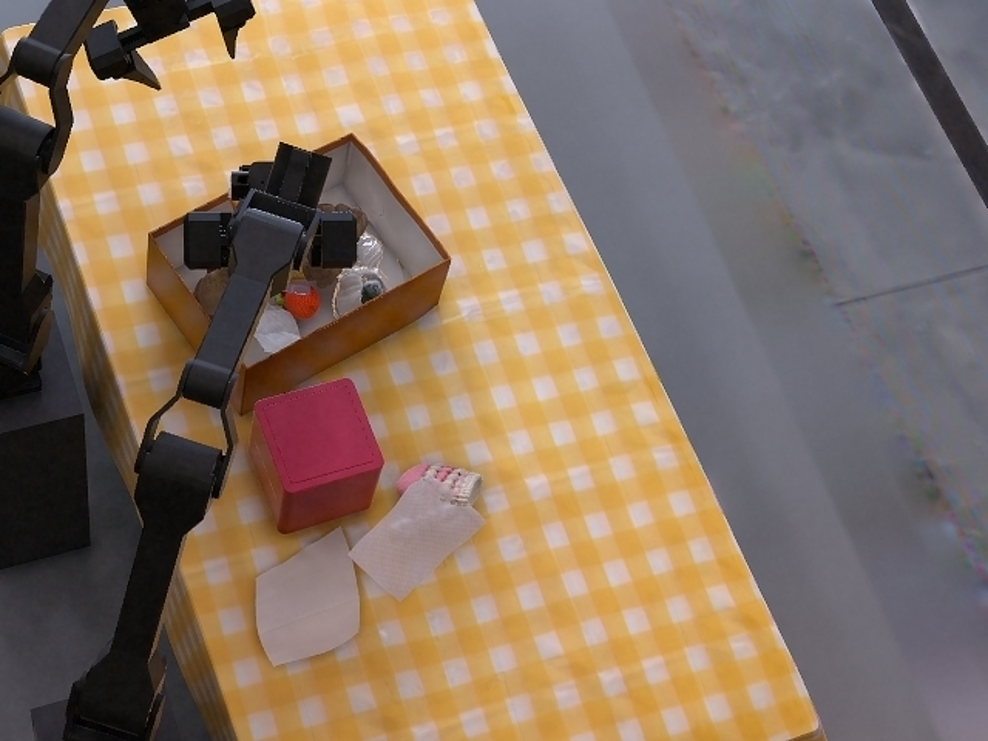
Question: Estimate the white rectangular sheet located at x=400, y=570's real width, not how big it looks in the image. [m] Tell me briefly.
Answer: The white rectangular sheet located at x=400, y=570: about 0.08 meters.

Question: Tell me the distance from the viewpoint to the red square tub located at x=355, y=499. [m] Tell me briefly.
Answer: Looks like 2.03 meters.

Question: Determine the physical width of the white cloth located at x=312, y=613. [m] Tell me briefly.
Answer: I'd say 0.12 meters.

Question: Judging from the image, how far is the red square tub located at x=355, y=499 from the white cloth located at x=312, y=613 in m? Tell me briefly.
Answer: roughly 0.14 meters

